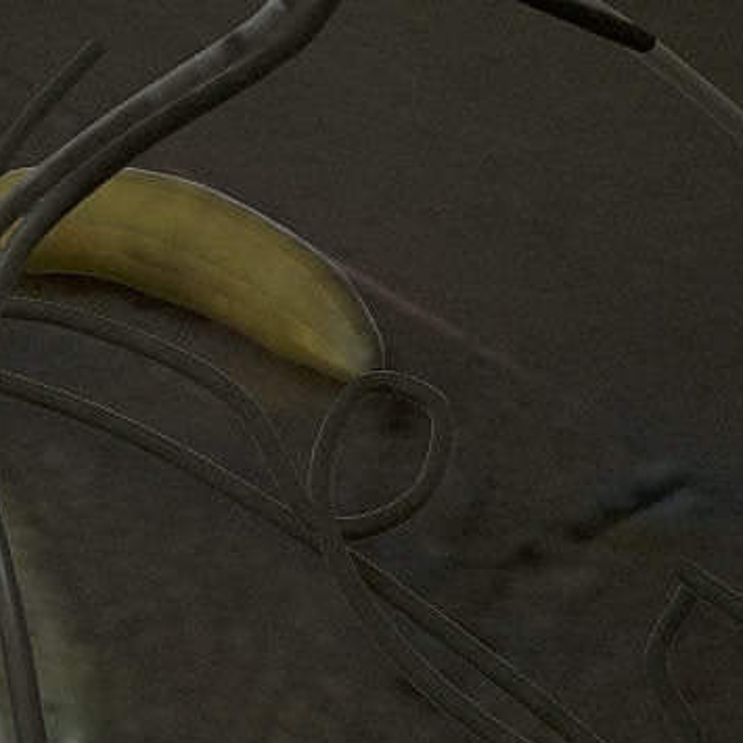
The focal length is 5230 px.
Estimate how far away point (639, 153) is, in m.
1.95
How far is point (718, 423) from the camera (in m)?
1.79
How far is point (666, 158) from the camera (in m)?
1.95
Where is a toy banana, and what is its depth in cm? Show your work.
Location: (210, 229)
Endpoints: (204, 313), (242, 203)
Span in pixels = sqrt((242 - 204)**2 + (313 - 203)**2) = 116 px
True span ~ 4.0 cm
Depth = focal length * true span / span in pixels = 5230 * 4.0 / 116 = 180.3 cm
